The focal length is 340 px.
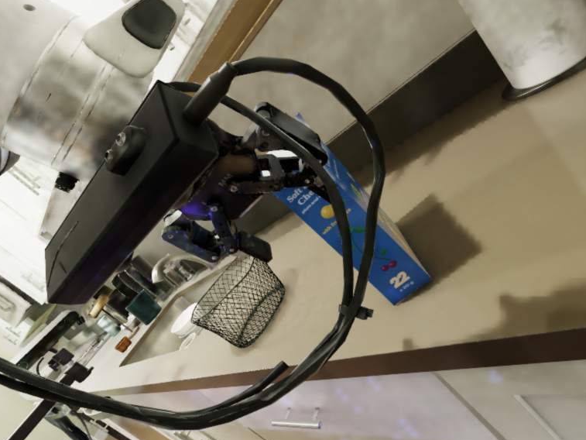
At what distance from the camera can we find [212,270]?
140.2cm

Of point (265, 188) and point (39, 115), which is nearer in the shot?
point (39, 115)

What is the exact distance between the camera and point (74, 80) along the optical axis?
0.561 ft

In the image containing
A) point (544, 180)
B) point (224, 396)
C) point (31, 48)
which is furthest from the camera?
point (224, 396)

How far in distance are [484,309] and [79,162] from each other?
0.353 m

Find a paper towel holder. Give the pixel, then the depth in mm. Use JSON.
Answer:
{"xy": [511, 91], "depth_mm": 585}

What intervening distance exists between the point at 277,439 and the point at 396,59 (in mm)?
925

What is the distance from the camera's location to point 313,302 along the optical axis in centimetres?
58.0

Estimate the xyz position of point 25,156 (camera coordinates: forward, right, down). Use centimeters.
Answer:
(19.2, -15.2, -3.6)

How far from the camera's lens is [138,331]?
1.627 meters

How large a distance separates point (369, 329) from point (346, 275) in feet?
0.934

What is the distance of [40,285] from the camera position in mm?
1694

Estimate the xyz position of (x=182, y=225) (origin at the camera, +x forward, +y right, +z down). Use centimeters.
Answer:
(28.4, -9.3, 0.4)

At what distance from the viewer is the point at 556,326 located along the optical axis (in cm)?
26.5

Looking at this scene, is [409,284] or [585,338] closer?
[585,338]

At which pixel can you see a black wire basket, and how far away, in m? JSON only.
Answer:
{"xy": [282, 294], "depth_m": 0.673}

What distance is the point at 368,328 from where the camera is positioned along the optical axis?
426 millimetres

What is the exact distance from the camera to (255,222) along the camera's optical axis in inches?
50.07

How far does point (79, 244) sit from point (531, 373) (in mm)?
381
